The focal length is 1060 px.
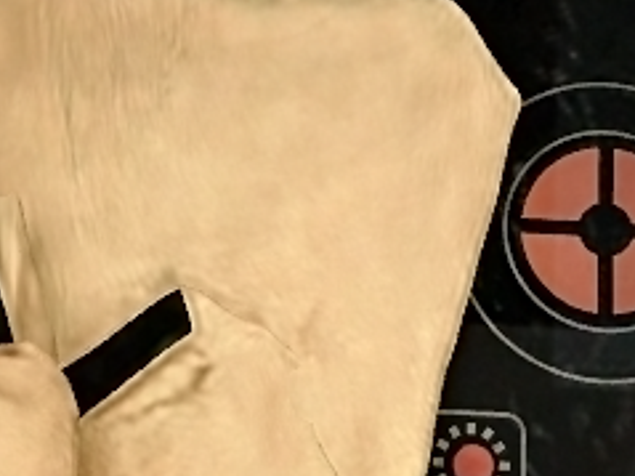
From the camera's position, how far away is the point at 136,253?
312mm

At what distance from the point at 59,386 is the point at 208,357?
0.04 metres

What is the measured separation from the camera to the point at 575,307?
0.31 metres

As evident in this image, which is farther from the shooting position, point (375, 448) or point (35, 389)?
point (375, 448)

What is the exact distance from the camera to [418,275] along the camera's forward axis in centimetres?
31.0

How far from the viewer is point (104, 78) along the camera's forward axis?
1.060ft

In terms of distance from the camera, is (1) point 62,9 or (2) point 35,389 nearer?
(2) point 35,389

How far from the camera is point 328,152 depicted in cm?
31.6

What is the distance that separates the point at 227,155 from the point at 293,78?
0.03m

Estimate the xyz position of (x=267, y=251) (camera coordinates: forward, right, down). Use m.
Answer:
(0.313, -0.015, 0.004)

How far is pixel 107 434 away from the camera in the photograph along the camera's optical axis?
29.6 cm

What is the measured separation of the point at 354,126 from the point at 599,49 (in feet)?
0.26

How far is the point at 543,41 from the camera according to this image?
0.33 meters

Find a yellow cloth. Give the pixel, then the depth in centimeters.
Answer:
(179, 405), 29.1 centimeters

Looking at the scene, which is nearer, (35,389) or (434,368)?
(35,389)

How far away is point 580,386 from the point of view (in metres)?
0.31

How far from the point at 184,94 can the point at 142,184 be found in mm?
30

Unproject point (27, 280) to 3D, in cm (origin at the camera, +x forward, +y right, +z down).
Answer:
(30.8, -8.4, 1.2)
